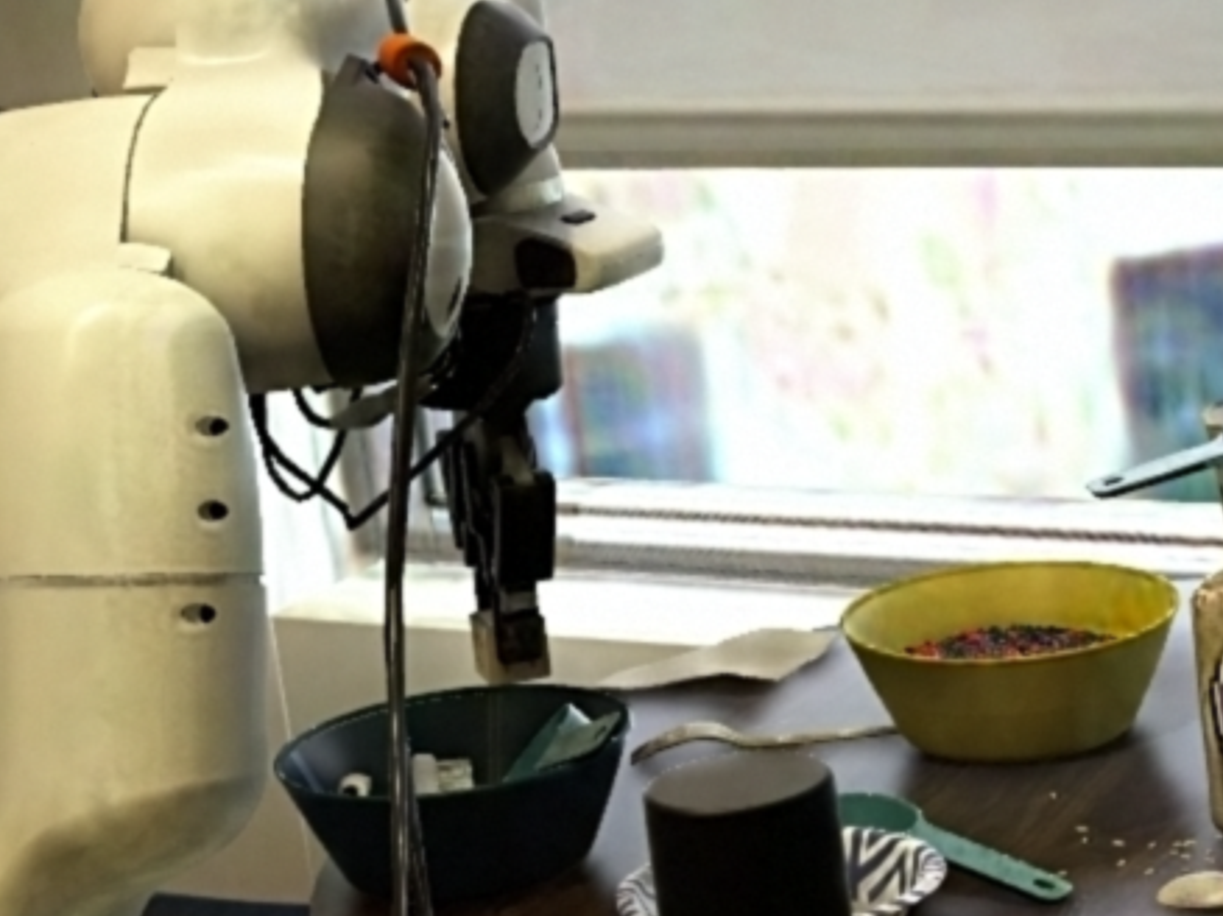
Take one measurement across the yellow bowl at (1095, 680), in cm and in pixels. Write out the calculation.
Actual size ≈ 15.0 cm
Edge pixels: (862, 670), (1161, 653)
Size in the image = √((1161 − 862)² + (670 − 653)²) = 299 px
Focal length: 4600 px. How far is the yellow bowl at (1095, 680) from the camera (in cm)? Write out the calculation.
Depth = focal length × actual size / size in the image = 4600 × 15.0 / 299 = 230.8 cm
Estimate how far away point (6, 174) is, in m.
1.639
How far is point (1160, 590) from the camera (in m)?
2.376
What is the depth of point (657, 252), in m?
2.138
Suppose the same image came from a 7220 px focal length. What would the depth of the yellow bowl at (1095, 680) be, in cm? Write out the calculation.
Depth = focal length × actual size / size in the image = 7220 × 15.0 / 299 = 362.2 cm
